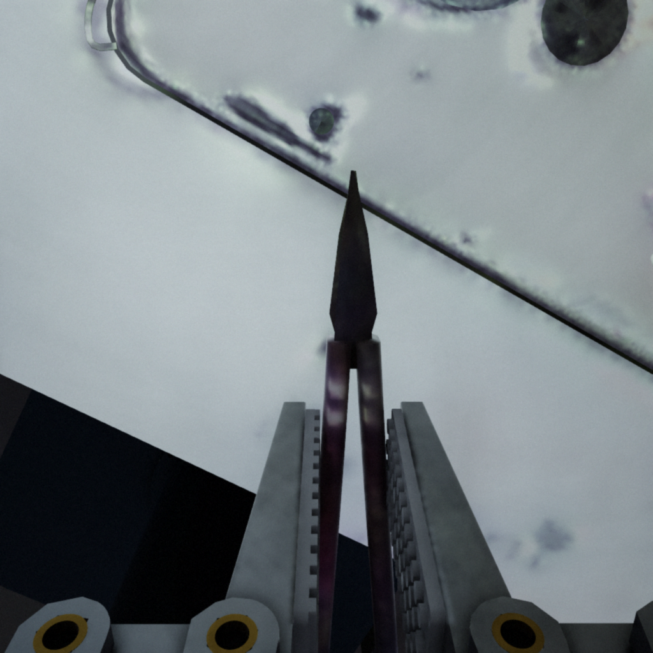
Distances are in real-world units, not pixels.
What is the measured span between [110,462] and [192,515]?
21.6 centimetres

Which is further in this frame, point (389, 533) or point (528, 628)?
point (389, 533)

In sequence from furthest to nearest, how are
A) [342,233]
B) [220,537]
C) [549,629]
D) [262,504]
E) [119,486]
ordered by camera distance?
1. [119,486]
2. [220,537]
3. [342,233]
4. [262,504]
5. [549,629]

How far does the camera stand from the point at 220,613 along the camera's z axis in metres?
0.07

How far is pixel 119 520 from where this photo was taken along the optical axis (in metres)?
0.78

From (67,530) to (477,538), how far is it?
31.62 inches

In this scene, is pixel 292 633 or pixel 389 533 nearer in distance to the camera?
pixel 292 633

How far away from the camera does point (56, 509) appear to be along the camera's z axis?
0.77 meters

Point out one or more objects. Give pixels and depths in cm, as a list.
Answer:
- dark thread snips (354, 261): 12.2 cm

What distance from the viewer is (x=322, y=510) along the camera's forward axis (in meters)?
0.13

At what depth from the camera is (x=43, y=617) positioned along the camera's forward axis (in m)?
0.07

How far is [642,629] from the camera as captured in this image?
73 millimetres

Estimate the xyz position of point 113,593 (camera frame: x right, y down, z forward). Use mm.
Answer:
(-280, 351, 807)

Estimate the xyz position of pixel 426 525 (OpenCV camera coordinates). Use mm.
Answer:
(16, 32, 97)

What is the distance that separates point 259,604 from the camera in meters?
0.08

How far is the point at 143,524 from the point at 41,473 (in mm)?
140

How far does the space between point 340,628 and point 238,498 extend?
0.33m

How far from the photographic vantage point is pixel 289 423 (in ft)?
0.40
